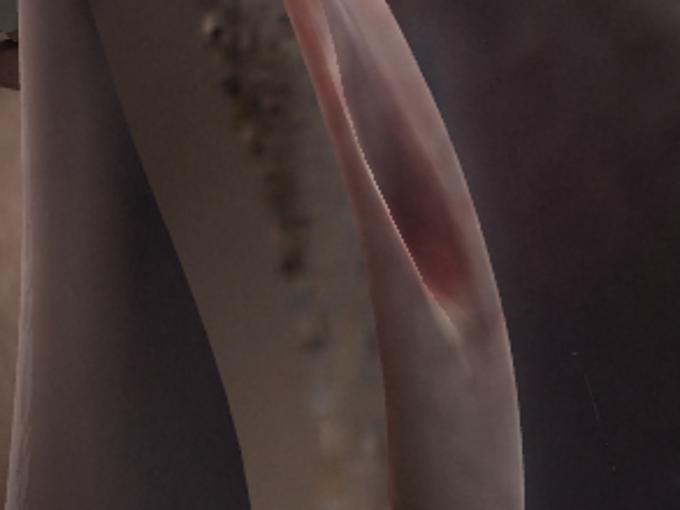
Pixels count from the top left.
how far away is the point at 507,54 from the camera in this shot
1. 104 mm
2. 868 mm
3. 428 mm
4. 211 mm
3
How far does the point at 145,112 lie from the point of view of this shot?
1. 334 mm
2. 101 mm
3. 184 mm
2
what depth is the point at 228,311 at
1. 95 mm
2. 51 mm
1
Need the closer of the point at 103,114 and the point at 641,497 to the camera.
1. the point at 103,114
2. the point at 641,497
1
